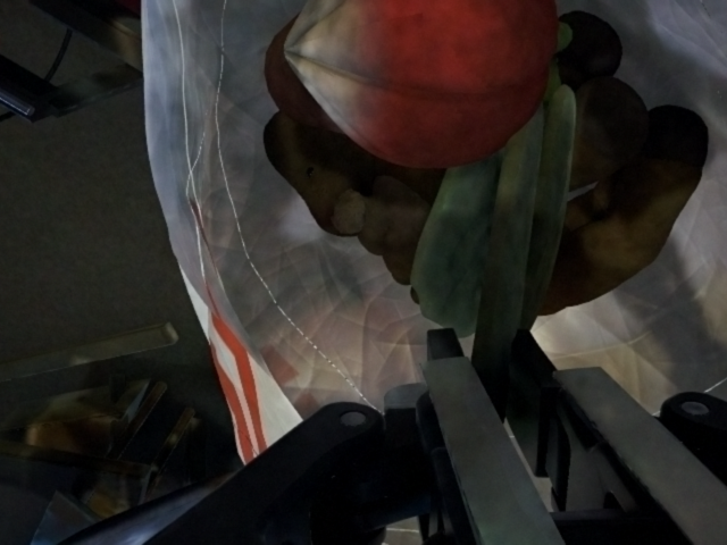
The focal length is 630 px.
pixel 357,533 distance from lens: 11.9 cm
pixel 209,23 distance to camera: 28.3 cm
measured depth of pixel 633,489: 8.9 cm
nearer to lens (pixel 594,434 / pixel 478,486): pixel 478,486
pixel 643,380 camera depth: 36.3 cm
sensor-to-pixel 19,6 distance: 116.8 cm
